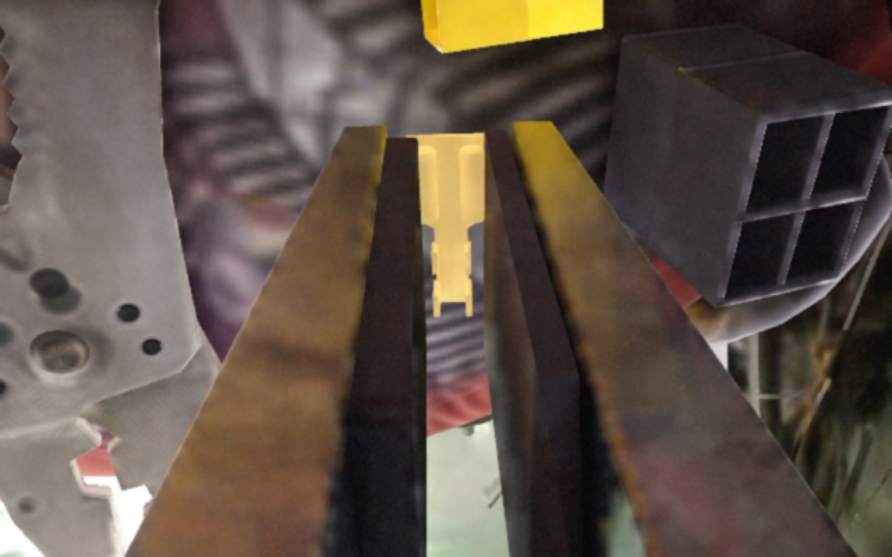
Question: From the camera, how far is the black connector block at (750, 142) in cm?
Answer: 8.7

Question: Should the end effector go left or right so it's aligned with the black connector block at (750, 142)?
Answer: right

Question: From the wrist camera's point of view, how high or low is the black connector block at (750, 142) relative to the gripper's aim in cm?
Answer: up 0.5

